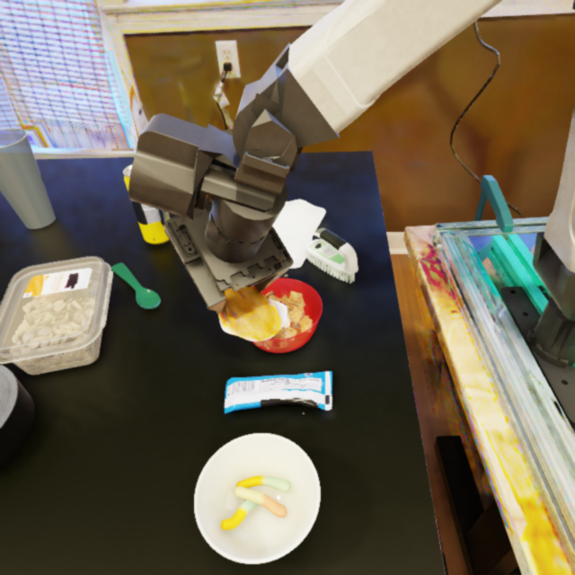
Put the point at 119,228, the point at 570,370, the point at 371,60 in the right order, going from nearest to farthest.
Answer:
the point at 371,60 → the point at 570,370 → the point at 119,228

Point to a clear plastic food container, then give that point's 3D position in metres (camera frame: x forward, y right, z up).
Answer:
(53, 307), at (0.584, -0.319, -0.028)

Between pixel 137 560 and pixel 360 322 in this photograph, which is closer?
pixel 137 560

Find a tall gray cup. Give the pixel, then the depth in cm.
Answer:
(23,185), 79.0 cm

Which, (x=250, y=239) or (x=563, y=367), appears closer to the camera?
(x=250, y=239)

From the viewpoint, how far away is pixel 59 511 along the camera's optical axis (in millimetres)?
447

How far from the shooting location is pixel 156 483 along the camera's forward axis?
464 millimetres

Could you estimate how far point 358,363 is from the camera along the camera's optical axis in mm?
569

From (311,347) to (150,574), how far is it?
0.313 m

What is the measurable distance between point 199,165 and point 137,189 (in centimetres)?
5.4

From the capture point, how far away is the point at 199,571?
15.75 inches

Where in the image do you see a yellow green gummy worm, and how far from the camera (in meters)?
(281, 482), 0.432 meters

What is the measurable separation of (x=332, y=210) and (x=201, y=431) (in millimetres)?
510

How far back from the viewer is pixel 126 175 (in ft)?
2.302

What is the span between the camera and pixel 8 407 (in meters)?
0.491

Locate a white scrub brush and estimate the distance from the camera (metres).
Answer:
(340, 262), 0.685 metres

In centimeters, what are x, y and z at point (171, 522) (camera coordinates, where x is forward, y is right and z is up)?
(43.4, -11.8, -23.8)

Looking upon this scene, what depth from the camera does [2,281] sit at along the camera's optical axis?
738 millimetres

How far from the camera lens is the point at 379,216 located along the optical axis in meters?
0.829

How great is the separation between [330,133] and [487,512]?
89.1cm

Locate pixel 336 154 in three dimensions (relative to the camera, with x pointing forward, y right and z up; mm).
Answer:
(1036, 119, 321)
